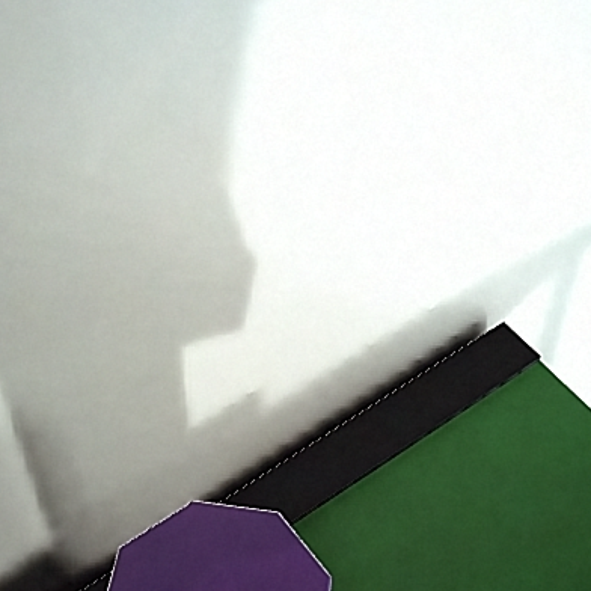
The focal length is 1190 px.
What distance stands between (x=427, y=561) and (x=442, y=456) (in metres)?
0.016

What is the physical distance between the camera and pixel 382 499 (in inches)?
6.14

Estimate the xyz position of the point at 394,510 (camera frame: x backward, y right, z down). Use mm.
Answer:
(-155, 13, 28)

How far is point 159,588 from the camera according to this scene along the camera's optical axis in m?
0.098

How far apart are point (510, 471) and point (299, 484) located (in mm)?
28

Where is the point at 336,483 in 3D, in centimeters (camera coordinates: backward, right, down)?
(-15.6, 0.5, 2.5)

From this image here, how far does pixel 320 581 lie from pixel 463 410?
0.070 meters

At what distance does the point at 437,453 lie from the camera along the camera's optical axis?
0.526 ft

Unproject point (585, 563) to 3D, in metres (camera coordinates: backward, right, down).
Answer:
(-0.150, 0.037, 0.034)

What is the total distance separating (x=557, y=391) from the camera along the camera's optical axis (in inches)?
6.56

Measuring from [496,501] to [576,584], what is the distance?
15 millimetres

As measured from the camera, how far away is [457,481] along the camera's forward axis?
6.20 inches

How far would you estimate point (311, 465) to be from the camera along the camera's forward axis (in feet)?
0.518

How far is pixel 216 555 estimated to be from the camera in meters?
0.100

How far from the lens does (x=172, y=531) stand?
0.331 ft

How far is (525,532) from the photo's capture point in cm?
15.3
